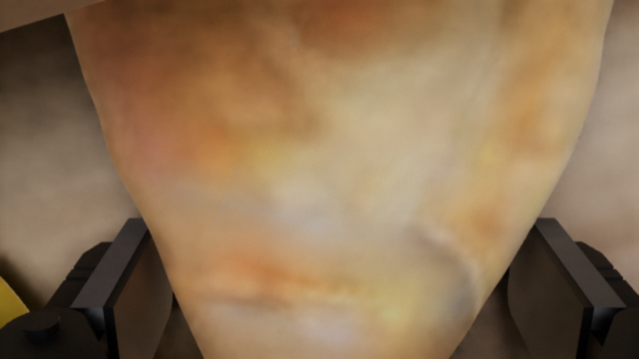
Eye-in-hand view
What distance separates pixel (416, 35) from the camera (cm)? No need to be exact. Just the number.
10
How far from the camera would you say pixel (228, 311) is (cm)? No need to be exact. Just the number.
12
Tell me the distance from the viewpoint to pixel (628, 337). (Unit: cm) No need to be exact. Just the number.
9
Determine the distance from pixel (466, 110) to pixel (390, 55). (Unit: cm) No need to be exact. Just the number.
2
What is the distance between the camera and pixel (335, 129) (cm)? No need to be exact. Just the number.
11
